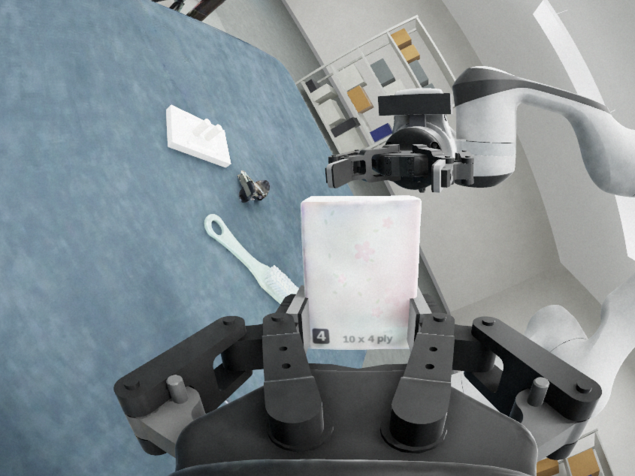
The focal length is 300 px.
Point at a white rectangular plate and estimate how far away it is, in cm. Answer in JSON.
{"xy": [201, 145], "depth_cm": 34.0}
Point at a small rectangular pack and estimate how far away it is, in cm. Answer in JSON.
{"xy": [355, 279], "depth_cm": 13.2}
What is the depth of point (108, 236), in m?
0.195
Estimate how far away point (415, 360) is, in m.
0.075
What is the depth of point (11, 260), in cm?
11.0
